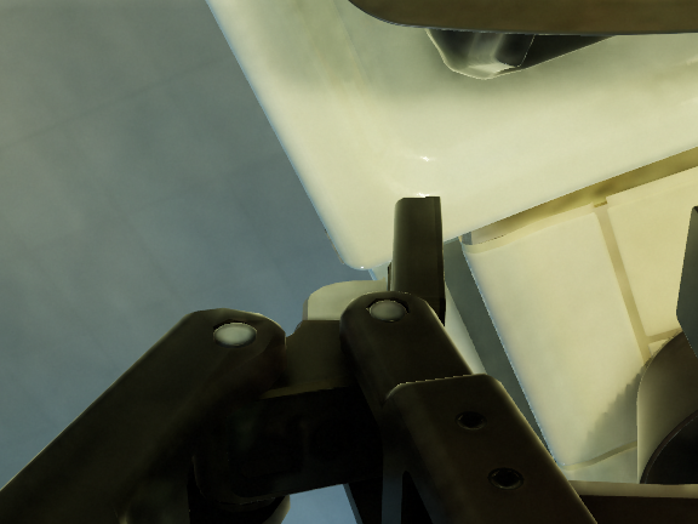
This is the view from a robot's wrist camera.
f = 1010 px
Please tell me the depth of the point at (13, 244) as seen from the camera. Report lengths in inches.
55.7 inches
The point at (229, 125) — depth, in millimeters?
1306 millimeters
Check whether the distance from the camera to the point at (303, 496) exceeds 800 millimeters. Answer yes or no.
yes
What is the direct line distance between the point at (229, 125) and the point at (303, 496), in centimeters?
70.7 centimeters
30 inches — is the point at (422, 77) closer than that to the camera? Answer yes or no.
yes
